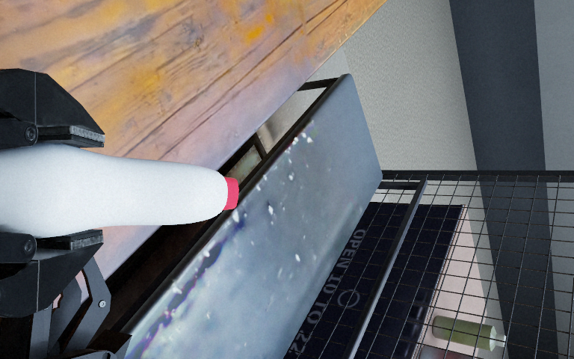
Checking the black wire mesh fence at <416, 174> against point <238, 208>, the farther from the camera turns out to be the black wire mesh fence at <416, 174>.
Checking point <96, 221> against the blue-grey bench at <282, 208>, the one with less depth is point <96, 221>.
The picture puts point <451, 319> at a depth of 111.2 centimetres.
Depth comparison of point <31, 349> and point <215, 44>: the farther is point <215, 44>.
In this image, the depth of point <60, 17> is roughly 37.1 centimetres.
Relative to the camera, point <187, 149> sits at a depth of 48.6 centimetres.
